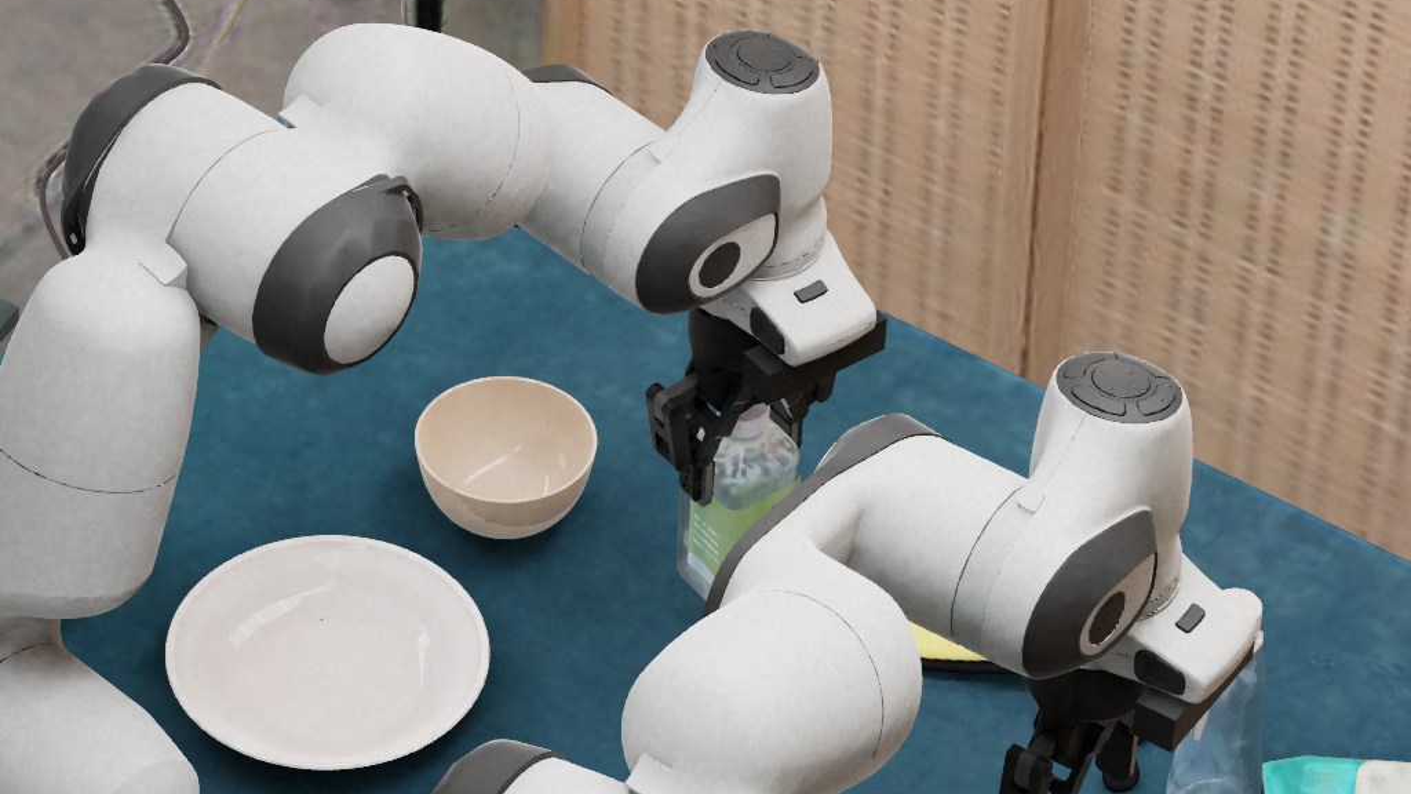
Measured across, the white plate comes to 0.20 m.
The beige bowl has a width of 0.11 m.
The camera sees the white plate at a depth of 4.50 m.
